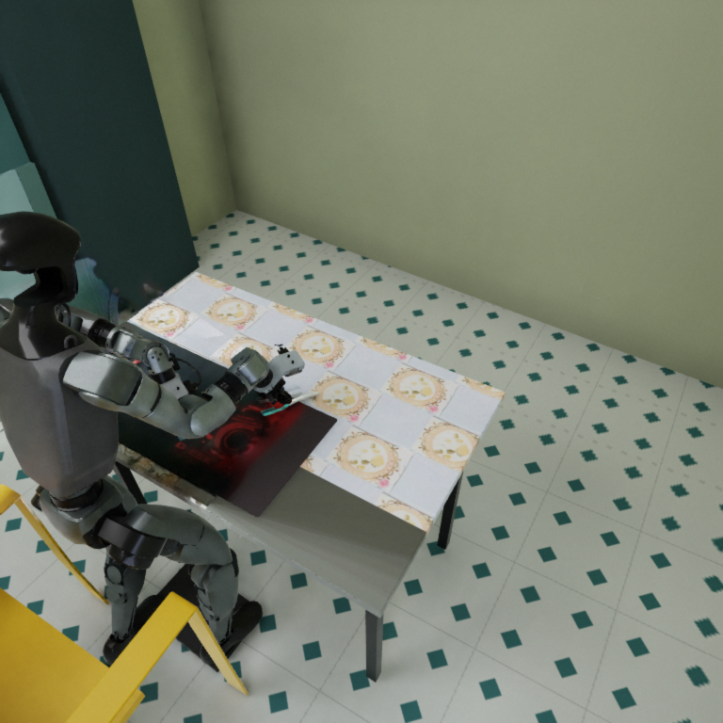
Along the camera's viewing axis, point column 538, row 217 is 91.2 inches out.
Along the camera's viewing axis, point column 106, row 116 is 86.8 inches out.
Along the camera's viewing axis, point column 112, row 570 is 57.3 inches out.
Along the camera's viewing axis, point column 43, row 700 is 44.7 inches out.
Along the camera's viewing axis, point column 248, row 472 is 46.8 inches out.
